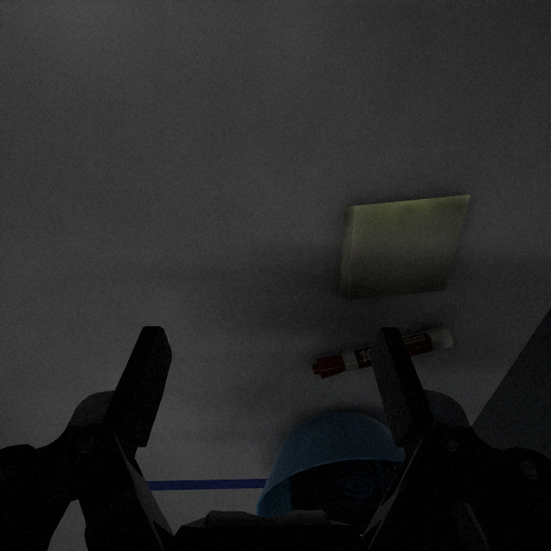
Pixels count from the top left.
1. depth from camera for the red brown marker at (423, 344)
approx. 10.2 inches
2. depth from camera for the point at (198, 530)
approx. 2.9 inches
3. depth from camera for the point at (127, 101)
approx. 6.7 inches
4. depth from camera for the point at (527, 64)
approx. 6.8 inches
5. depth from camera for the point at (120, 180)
approx. 7.5 inches
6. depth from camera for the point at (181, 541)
approx. 2.9 inches
